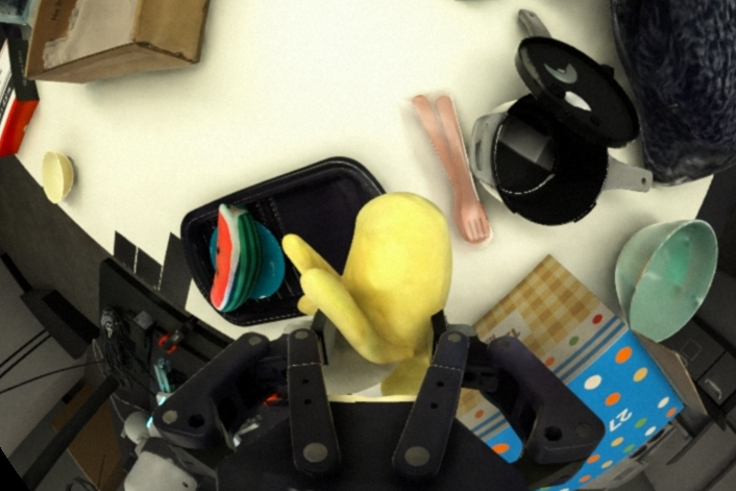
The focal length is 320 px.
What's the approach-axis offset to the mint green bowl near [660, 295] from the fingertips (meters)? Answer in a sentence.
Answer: Along the tool axis, the mint green bowl near [660, 295] sits beyond the tool tip by 0.141 meters.
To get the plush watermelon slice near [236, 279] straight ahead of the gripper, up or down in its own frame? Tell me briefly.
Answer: Move down.
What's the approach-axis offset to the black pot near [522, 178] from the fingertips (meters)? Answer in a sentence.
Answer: Along the tool axis, the black pot near [522, 178] sits beyond the tool tip by 0.174 meters.
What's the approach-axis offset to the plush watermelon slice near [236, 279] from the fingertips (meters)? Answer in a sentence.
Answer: Along the tool axis, the plush watermelon slice near [236, 279] sits beyond the tool tip by 0.118 meters.
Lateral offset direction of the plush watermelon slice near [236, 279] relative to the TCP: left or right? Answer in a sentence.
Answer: For alignment with the plush watermelon slice near [236, 279], the direction of travel is left.
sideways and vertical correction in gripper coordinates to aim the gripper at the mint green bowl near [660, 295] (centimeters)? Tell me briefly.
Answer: It's 37.8 centimeters right and 11.4 centimeters down.
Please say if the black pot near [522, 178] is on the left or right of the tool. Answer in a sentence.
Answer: The black pot near [522, 178] is positioned to the gripper's right.
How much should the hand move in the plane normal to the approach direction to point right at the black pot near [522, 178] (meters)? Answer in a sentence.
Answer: It's 0.142 meters right and 0.037 meters up in the gripper's frame.
